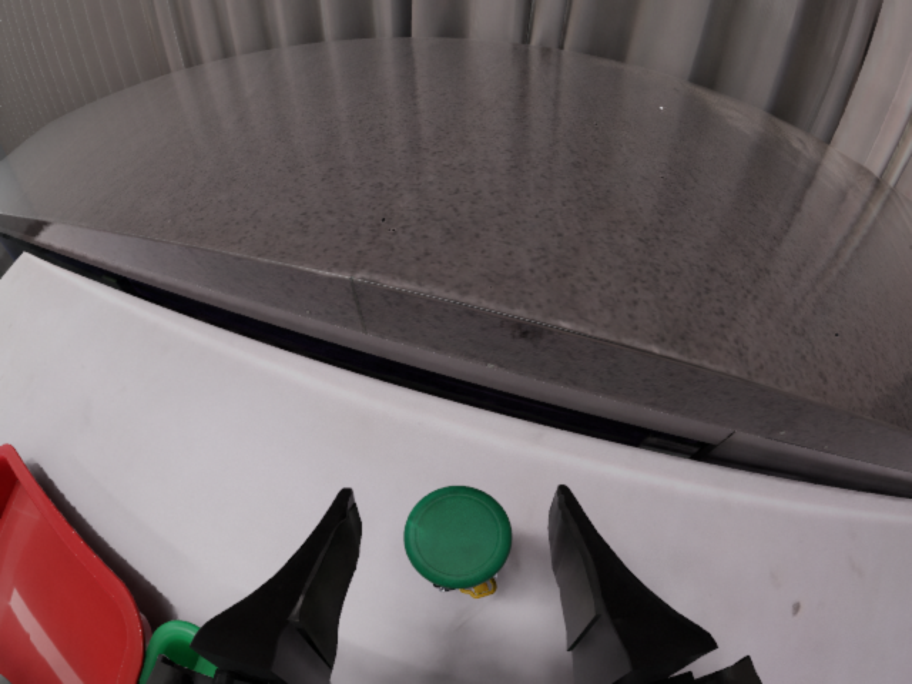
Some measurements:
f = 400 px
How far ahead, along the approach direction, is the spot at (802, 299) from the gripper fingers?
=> 7.1 cm
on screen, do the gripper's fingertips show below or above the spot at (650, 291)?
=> Below
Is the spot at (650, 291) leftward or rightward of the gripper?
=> Right
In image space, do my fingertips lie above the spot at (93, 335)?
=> No
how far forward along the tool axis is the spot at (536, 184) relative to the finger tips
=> 14.9 cm
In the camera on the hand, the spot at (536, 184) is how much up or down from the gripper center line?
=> Up by 9.3 cm
